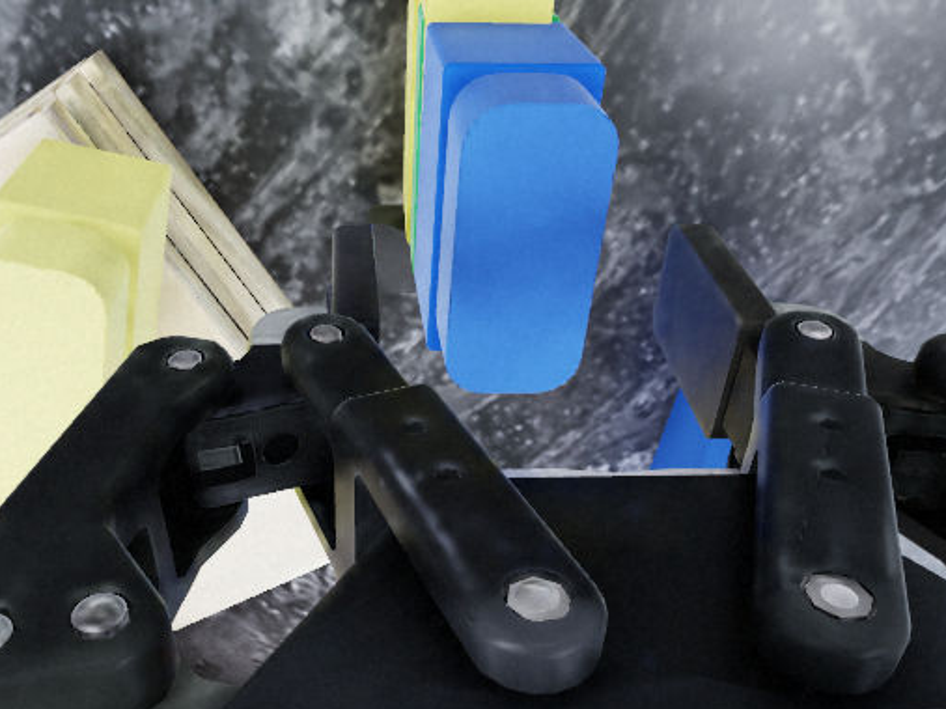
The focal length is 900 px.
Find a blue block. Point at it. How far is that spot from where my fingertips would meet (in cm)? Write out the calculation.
Where the fingertips would meet: at (513, 265), depth ≈ 16.9 cm
Blue block: at (514, 305), depth ≈ 18.1 cm
Forward = object depth − fingertip depth = 18.1 − 16.9 = 1.2 cm
Right of the fingertips ≈ 0.2 cm
Down from the fingertips ≈ 0.6 cm
Total distance = √(forward² + right² + down²) = √(1.2² + 0.2² + 0.6²) = 1.4 cm
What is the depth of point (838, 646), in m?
0.073
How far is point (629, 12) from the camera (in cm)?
25.4
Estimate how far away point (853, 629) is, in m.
0.074
